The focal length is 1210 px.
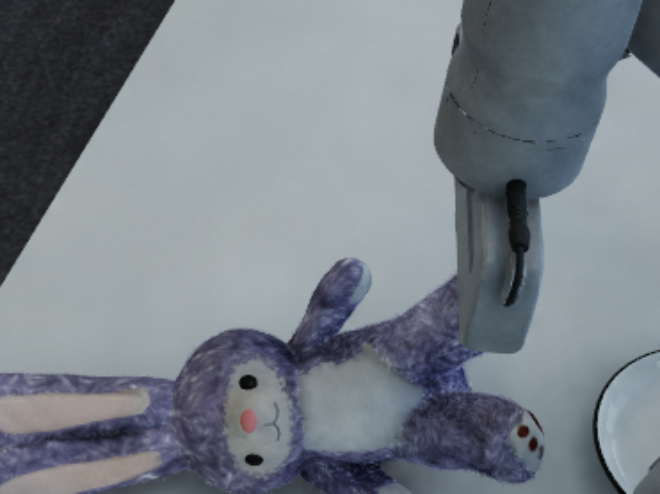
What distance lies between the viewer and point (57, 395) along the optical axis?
34.70 inches

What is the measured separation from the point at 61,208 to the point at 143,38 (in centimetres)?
141.1

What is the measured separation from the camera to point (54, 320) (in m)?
1.01

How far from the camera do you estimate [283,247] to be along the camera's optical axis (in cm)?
107.8

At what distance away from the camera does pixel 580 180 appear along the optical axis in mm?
1149

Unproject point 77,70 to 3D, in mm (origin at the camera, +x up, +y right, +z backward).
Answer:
(350, -499, -2377)

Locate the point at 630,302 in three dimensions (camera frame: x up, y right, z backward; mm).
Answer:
(-49, 259, -1051)

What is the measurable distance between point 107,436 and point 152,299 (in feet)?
0.58

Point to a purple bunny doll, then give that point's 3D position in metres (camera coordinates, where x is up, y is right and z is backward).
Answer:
(219, 429), at (-0.130, -0.079, -0.853)

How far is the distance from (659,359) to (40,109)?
1.59 meters

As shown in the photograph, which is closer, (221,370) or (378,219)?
(221,370)

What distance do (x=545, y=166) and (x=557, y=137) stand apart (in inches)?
0.84

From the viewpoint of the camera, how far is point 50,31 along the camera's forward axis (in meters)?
2.46

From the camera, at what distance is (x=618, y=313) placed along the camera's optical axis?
104.2cm

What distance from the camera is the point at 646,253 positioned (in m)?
1.09

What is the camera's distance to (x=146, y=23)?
8.139 feet

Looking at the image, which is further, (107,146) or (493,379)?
(107,146)

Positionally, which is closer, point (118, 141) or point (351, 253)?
point (351, 253)
